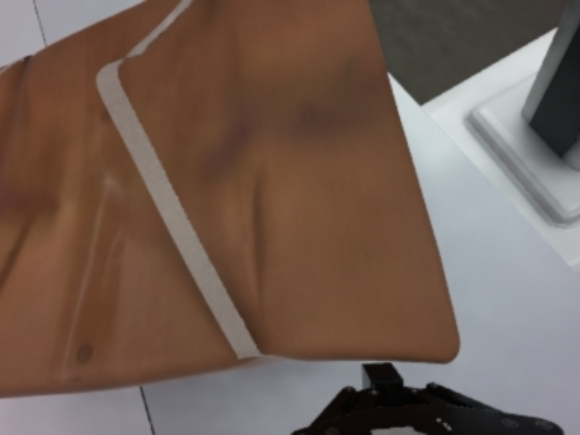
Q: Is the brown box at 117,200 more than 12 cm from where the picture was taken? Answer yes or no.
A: yes
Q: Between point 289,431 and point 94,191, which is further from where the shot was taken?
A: point 289,431
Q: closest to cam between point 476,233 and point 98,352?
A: point 98,352
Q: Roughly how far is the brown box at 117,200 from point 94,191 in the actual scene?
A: approximately 2.4 cm
